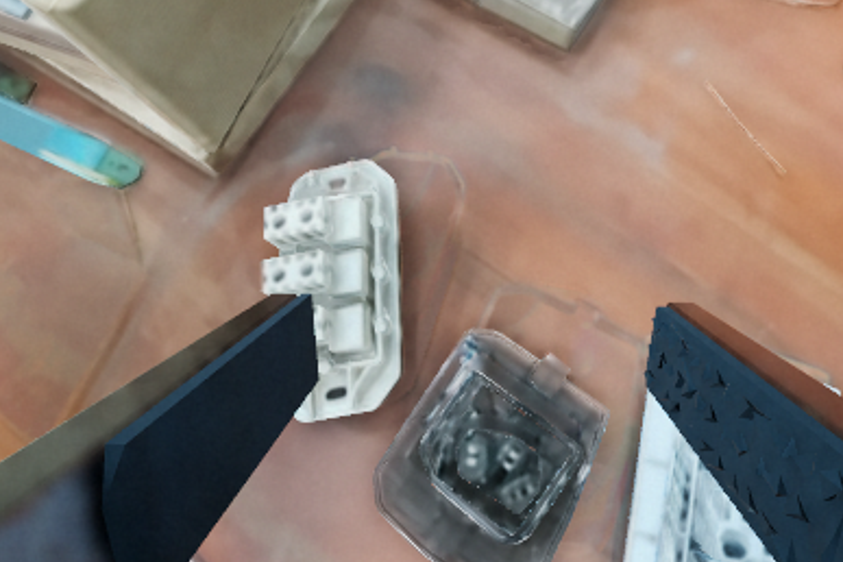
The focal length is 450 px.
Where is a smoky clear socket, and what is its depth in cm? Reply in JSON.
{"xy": [458, 460], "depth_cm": 15.1}
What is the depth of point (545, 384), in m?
0.17
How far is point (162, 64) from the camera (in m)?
0.14
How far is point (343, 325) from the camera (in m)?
0.16
